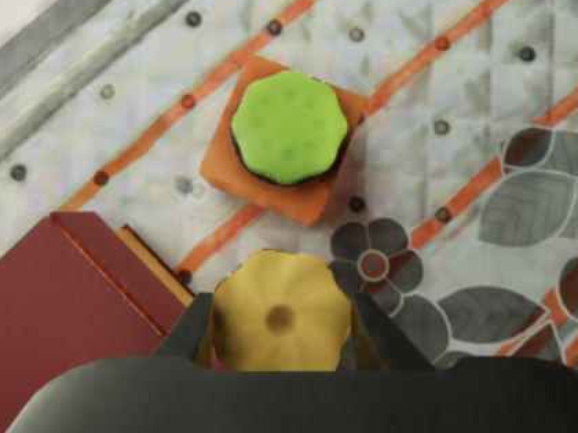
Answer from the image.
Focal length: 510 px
Q1. I'm curious how wide the green round toy biscuit near 285,114 is.
A. 8.0 cm B. 4.3 cm
A1. B

Q2. The small yellow round cookie near 264,315 to the green round toy biscuit near 285,114, how far?
A. 15.2 cm B. 8.9 cm
A2. B

Q3. I'm trying to figure out if the small yellow round cookie near 264,315 or the green round toy biscuit near 285,114 is closer to the camera. Which?
A. the small yellow round cookie B. the green round toy biscuit
A3. A

